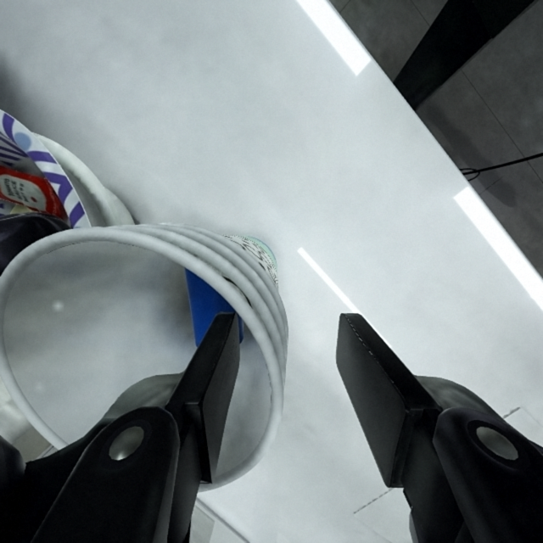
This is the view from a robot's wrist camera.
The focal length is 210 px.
Query: What is the two-direction offset between the gripper axis and the spot at pixel column 86, row 358?
1) left by 8 centimetres, down by 1 centimetre 2) right by 8 centimetres, down by 1 centimetre
Result: 1
Query: What is the two-direction offset between the gripper axis and the spot at pixel column 9, row 249?
1) right by 15 centimetres, up by 2 centimetres 2) left by 15 centimetres, up by 2 centimetres 3) right by 15 centimetres, down by 2 centimetres 4) left by 15 centimetres, down by 2 centimetres
Result: 2
Query: What is the two-direction offset between the gripper axis and the spot at pixel column 403, row 532?
1) right by 16 centimetres, up by 35 centimetres 2) right by 16 centimetres, down by 35 centimetres 3) left by 16 centimetres, up by 35 centimetres 4) left by 16 centimetres, down by 35 centimetres
Result: 2
Query: Distance from the jaw tips to the spot at pixel column 9, row 249 along the approach axis? Report lengths in cm. Roughly is fine.
Result: 5 centimetres
